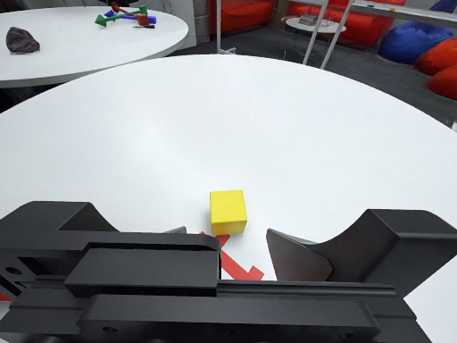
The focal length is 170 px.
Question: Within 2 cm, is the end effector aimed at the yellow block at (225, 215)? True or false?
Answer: false

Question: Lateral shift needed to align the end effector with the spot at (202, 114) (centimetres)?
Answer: 7.1 cm left

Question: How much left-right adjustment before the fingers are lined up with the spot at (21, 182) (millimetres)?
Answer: 373 mm left

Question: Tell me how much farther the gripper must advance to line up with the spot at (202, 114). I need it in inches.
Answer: around 14.3 in

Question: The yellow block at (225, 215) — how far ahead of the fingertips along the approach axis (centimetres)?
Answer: around 5.9 cm

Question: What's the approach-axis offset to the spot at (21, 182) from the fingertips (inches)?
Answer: around 5.6 in

